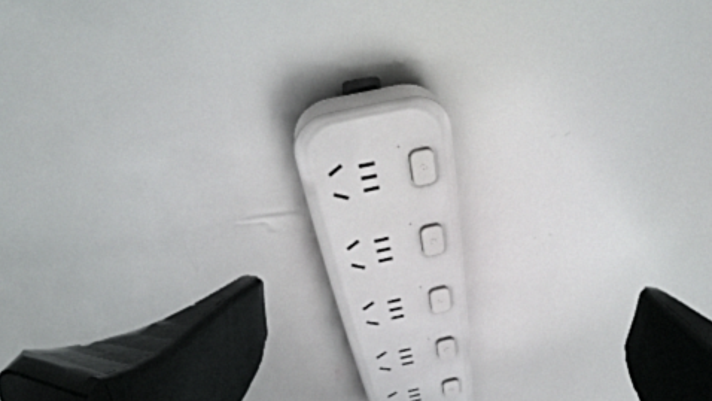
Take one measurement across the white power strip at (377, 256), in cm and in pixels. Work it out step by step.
True size ≈ 7.2 cm
Edge pixels: (324, 261), (463, 248)
Size in pixels = sqrt((463 - 324)^2 + (261 - 248)^2) = 140 px
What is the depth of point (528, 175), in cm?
27.2
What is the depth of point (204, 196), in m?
0.237
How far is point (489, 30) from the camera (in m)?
0.225
